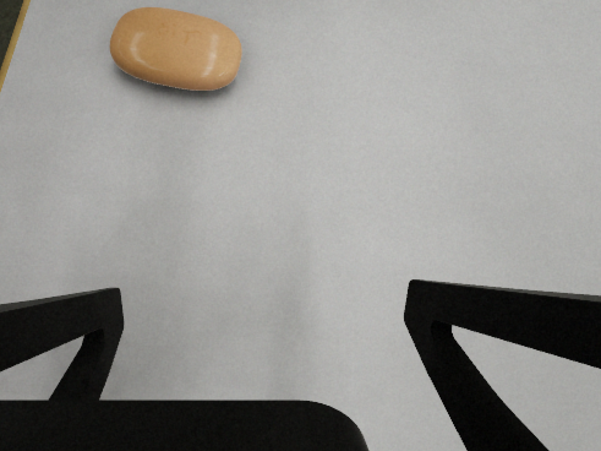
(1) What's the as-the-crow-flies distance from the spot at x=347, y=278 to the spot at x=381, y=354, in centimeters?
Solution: Around 4.7 cm
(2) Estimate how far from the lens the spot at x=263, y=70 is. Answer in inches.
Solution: Around 9.9 in
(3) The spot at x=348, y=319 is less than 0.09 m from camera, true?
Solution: No
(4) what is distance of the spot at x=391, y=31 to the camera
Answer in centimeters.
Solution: Around 28.2 cm
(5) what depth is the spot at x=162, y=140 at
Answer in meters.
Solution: Around 0.220 m
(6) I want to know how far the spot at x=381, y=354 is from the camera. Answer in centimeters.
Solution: Around 20.7 cm
